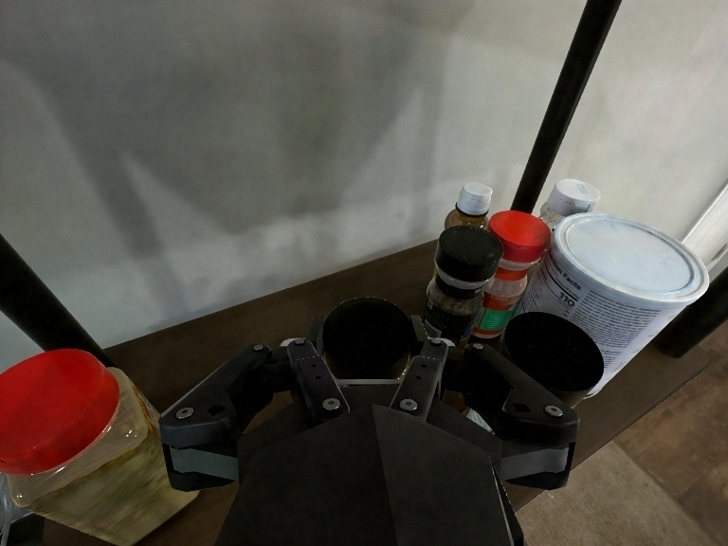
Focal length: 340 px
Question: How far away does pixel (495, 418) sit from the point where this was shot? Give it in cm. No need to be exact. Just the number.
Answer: 14

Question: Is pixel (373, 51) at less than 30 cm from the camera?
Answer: no

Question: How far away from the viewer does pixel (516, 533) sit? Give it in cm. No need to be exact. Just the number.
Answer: 7

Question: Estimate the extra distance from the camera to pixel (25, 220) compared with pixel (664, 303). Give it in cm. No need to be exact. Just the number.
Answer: 12

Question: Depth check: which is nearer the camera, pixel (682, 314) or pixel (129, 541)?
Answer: pixel (129, 541)

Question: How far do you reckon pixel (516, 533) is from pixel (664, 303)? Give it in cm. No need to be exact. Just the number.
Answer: 23

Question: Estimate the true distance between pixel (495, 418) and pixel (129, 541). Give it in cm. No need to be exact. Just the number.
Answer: 26

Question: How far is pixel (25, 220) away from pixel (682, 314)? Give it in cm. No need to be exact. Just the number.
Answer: 66

